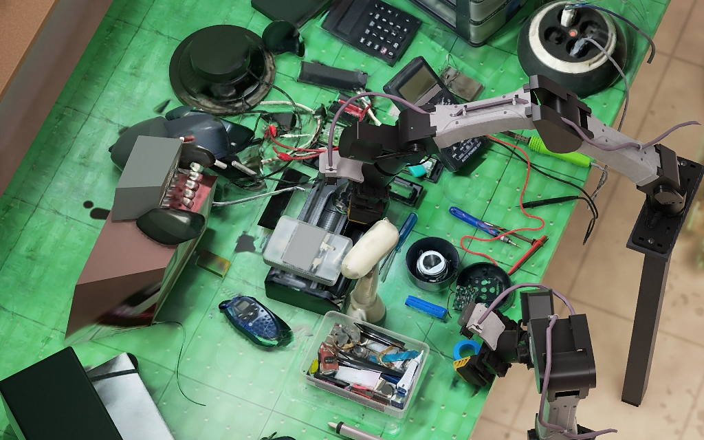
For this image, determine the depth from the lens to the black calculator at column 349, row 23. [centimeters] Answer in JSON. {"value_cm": 475}
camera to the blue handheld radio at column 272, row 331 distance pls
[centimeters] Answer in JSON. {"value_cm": 442}
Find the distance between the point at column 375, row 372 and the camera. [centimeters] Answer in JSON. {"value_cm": 437}
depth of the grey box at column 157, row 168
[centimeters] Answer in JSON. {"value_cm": 437}
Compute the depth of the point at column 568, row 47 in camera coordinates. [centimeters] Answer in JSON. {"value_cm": 467}
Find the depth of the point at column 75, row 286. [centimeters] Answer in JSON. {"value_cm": 434}
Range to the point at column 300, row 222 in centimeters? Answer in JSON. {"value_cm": 445}
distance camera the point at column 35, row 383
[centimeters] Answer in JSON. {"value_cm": 423}
